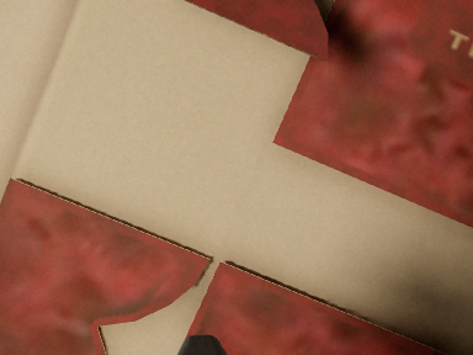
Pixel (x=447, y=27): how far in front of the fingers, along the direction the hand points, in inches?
4.9 in.
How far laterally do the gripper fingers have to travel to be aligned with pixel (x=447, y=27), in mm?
Right: 77 mm.
